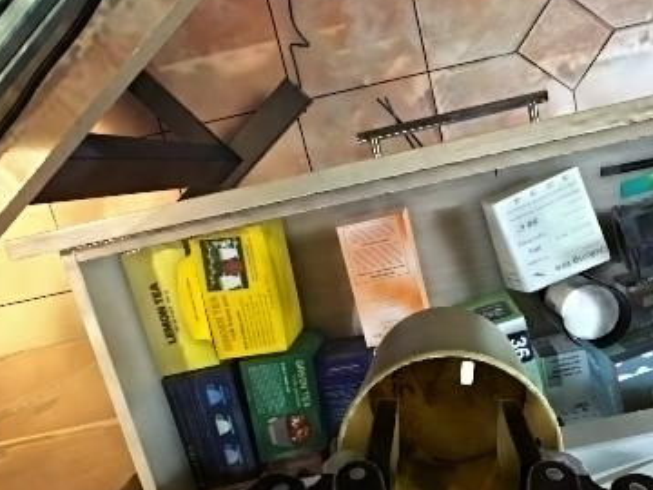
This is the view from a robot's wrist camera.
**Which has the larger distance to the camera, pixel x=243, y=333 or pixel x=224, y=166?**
Pixel x=224, y=166

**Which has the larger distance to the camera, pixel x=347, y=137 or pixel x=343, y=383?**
Pixel x=347, y=137

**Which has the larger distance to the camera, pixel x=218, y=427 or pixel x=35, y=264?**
Pixel x=35, y=264

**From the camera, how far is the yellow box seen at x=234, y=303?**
Around 19.9 inches

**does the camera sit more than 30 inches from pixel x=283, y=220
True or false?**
False

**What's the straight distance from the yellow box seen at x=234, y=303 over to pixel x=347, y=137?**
Around 32.9 inches

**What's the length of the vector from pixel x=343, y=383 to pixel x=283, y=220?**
Around 7.8 inches

